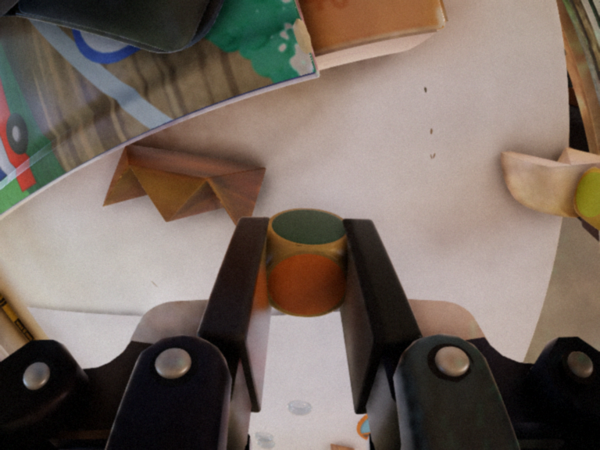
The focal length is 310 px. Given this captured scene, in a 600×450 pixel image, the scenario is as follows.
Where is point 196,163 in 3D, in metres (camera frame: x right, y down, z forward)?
(-0.039, -0.023, 0.109)

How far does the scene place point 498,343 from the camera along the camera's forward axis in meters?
0.156

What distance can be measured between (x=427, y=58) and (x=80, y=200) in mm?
173

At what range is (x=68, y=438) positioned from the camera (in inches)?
0.93

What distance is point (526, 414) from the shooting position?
2.6cm

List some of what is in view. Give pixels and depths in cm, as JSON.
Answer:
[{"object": "clear small disc", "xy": [294, 405], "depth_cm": 18.8}, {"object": "yellow crayon", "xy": [18, 324], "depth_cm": 20.5}, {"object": "curved wooden toy", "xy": [537, 173], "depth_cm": 8.7}]

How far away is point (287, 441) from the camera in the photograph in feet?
0.771

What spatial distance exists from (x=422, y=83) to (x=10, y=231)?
0.873 ft

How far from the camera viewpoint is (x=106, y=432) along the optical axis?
2.6 cm

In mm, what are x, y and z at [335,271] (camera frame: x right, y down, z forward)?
(7, 9, 62)

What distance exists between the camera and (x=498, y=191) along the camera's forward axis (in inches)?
4.40

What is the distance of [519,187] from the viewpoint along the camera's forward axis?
9.9 centimetres

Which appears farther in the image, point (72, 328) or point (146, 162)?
point (72, 328)

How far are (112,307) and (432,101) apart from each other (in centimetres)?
21.0

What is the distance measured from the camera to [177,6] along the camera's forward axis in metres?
0.036

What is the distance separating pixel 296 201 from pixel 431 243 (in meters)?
0.062

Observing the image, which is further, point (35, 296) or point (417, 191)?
point (35, 296)

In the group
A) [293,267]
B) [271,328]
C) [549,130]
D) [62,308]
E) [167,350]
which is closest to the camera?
[167,350]
